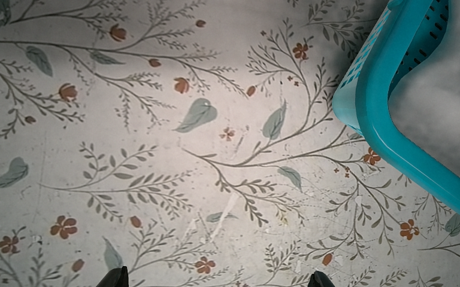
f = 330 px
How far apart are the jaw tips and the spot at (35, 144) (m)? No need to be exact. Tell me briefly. roughly 0.19 metres
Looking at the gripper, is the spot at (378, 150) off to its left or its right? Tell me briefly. Easy: right.
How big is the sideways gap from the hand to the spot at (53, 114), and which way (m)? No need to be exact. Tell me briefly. Estimate: 0.12 metres to the left.
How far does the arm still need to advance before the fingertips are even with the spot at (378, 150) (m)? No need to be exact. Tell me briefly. 0.07 metres from the fingertips.
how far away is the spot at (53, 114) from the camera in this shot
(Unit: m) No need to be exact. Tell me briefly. The depth is 0.23 metres.
